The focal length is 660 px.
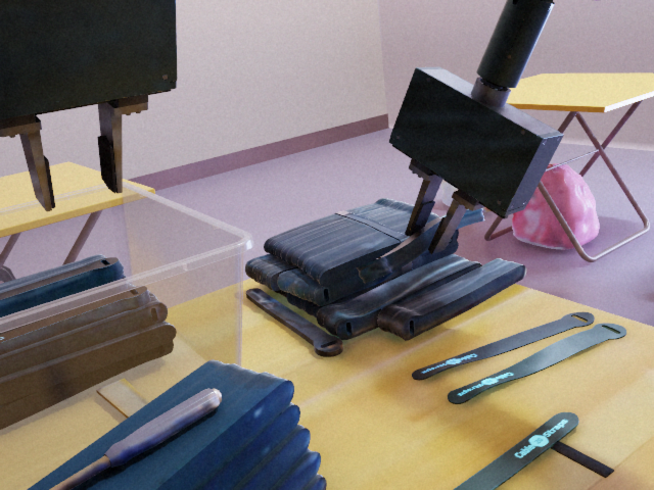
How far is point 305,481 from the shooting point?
43.8 cm

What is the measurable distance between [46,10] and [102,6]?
3.6 cm

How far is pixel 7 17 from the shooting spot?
1.301 ft

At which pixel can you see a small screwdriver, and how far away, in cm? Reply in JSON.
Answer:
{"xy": [141, 445], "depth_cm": 36.4}

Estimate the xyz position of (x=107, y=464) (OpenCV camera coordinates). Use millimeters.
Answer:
(-118, 118, 353)

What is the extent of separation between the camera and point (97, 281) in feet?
2.186

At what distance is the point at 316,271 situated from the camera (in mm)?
700

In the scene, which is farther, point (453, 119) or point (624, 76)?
point (624, 76)

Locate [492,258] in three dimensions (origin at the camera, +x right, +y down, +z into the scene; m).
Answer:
(0.540, 0.045, 2.154)

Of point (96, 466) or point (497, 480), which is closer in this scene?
point (96, 466)

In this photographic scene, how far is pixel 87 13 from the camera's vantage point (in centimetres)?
42.5

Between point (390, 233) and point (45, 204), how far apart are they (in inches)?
15.45

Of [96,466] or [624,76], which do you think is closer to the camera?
[96,466]

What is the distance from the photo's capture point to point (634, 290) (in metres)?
1.820

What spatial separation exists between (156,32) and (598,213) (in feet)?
7.468

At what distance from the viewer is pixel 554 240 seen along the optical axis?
84.02 inches

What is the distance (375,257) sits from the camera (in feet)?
2.368

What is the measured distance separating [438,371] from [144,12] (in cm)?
37.5
